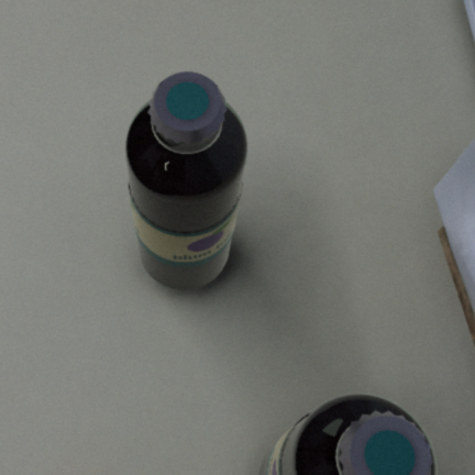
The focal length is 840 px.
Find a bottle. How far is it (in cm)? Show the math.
Position in the image: (176, 156)
Edges: (128, 180), (242, 180)
Apparent size = 242 - 128 = 114 px
True size ≈ 4.8 cm
Depth = focal length · true size / apparent size = 840 · 4.8 / 114 = 35.4 cm
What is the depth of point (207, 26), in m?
0.531
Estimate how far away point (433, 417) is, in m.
0.445
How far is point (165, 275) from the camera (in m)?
0.451
